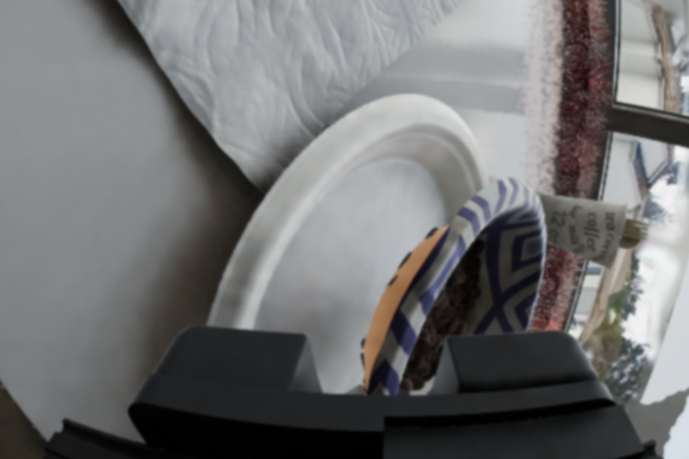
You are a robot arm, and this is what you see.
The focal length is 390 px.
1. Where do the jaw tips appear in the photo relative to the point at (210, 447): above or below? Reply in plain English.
In the photo, the jaw tips are above the point at (210, 447).
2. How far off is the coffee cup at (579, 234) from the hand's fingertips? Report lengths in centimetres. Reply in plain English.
Straight-line range from the fingertips to the coffee cup at (579, 234): 36.9 centimetres.
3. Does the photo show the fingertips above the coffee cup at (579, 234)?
No.
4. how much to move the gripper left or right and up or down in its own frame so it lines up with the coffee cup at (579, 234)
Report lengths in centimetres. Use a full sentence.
In the gripper's frame, pointing the fingers straight at the coffee cup at (579, 234) calls for a shift of 24.0 centimetres to the right and 6.2 centimetres down.
